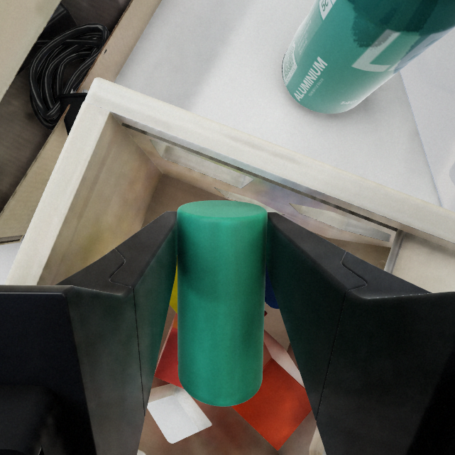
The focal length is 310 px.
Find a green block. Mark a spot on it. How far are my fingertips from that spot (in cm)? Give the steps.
Where the fingertips would meet: at (215, 226), depth ≈ 11.0 cm
Green block: at (229, 370), depth ≈ 9.5 cm
Forward = object depth − fingertip depth = 9.5 − 11.0 = -1.5 cm
Right of the fingertips ≈ 0.3 cm
Down from the fingertips ≈ 4.2 cm
Total distance = √(forward² + right² + down²) = √((-1.5)² + 0.3² + 4.2²) = 4.5 cm
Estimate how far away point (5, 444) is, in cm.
3.4
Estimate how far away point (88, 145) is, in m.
0.091
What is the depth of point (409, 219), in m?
0.087
